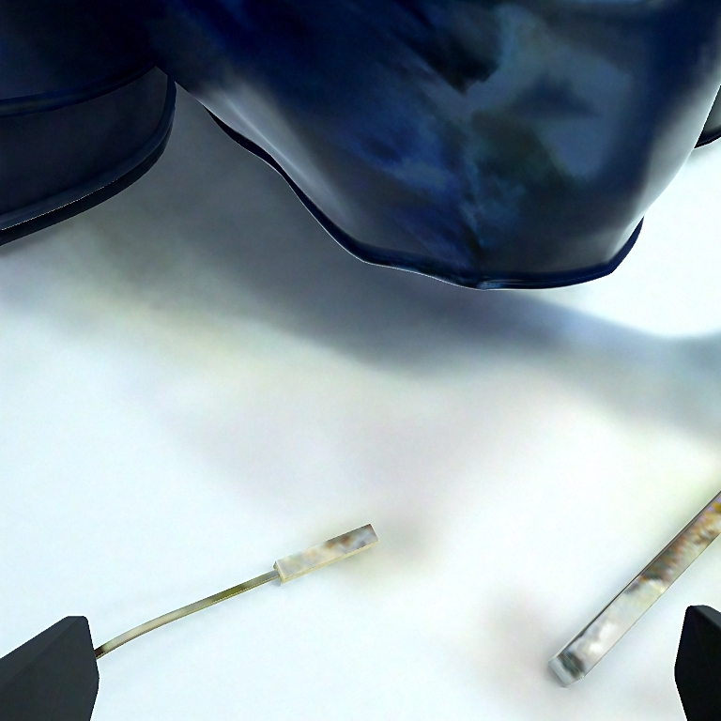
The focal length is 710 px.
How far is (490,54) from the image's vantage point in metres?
0.237

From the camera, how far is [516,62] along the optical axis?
240 millimetres

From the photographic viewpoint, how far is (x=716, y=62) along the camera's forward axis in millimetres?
303

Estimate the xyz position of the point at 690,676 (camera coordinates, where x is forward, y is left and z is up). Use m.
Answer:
(0.103, -0.048, -0.046)

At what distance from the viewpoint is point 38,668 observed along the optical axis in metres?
0.093

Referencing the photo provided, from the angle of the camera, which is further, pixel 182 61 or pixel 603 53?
pixel 182 61

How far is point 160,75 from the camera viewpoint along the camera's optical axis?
412 millimetres

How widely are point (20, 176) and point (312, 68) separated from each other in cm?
18.4

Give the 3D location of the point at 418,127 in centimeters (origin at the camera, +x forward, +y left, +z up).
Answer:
(26.6, -2.1, 8.7)

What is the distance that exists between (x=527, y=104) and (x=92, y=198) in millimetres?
261

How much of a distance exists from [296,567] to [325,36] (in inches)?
8.27

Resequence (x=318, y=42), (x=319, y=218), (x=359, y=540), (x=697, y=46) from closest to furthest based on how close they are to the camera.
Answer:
(x=318, y=42) < (x=697, y=46) < (x=359, y=540) < (x=319, y=218)

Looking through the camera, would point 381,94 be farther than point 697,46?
No

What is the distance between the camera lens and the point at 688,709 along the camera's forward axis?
104 mm

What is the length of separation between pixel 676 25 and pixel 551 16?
5.7 centimetres

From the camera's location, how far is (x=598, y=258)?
35.0 centimetres

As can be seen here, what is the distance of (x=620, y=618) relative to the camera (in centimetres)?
31.6
